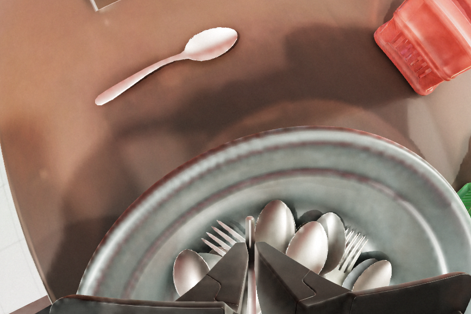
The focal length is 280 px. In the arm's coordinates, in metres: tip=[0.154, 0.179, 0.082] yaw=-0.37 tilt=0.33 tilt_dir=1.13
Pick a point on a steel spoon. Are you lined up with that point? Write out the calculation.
Steel spoon: at (198, 49)
Going straight down, the gripper lands at: (232, 227)
Offset right in the picture ~ -0.031 m
Offset up in the picture ~ 0.179 m
Picture right, in the arm's axes = (cos(yaw), sin(yaw)) = (cos(-0.37), sin(-0.37)) = (0.932, -0.362)
Picture up, in the arm's axes = (-sin(yaw), cos(yaw)) = (0.362, 0.932)
Move = offset right * picture right + offset up * picture up = -0.031 * (0.932, -0.362) + 0.179 * (0.362, 0.932) = (0.036, 0.178) m
Goal = tip + move = (0.154, 0.179) + (0.036, 0.178) = (0.190, 0.357) m
Distance to move = sqrt(0.036**2 + 0.178**2) = 0.182 m
Lined up (within 0.02 m)? 0.182 >= 0.02, so no
